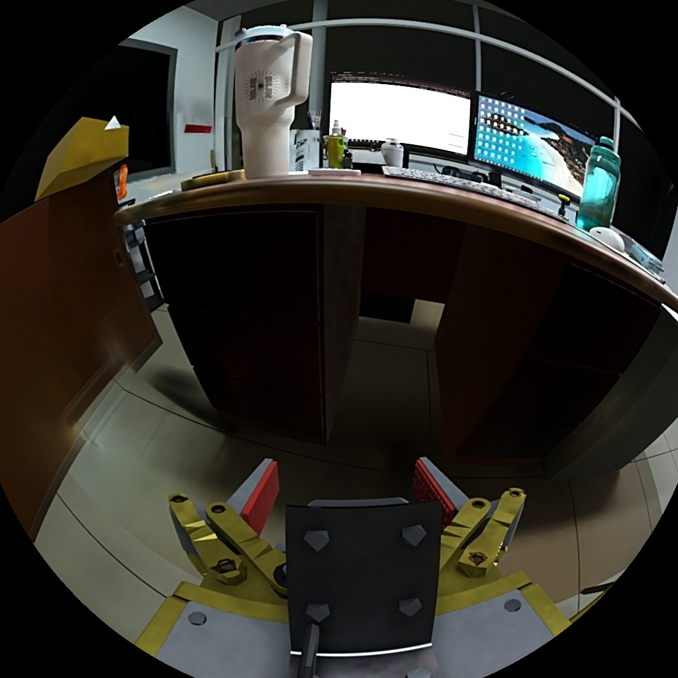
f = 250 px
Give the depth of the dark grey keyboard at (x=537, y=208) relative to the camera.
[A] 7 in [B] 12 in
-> [B] 12 in
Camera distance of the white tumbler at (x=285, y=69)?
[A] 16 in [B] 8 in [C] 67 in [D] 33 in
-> [B] 8 in
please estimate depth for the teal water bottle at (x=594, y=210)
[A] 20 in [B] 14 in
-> [B] 14 in
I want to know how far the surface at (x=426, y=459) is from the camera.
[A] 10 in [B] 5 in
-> [B] 5 in
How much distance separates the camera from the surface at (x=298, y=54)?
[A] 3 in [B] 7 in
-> [B] 7 in
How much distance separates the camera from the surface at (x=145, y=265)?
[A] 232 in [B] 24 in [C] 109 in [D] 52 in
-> [D] 52 in
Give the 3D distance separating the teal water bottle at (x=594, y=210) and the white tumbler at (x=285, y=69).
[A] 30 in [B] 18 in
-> [A] 30 in
